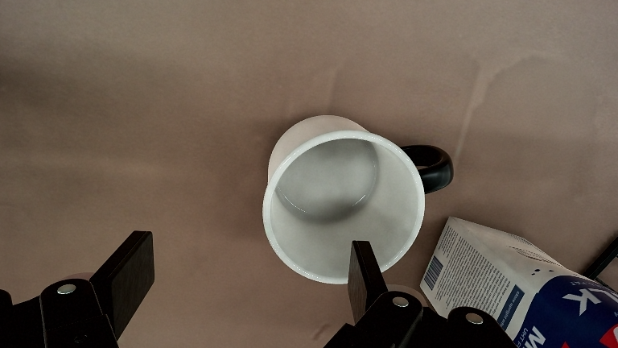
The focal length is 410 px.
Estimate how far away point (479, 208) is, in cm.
34.4
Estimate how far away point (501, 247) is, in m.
0.289
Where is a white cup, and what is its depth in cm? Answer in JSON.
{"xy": [363, 197], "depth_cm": 32.3}
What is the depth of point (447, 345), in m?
0.107
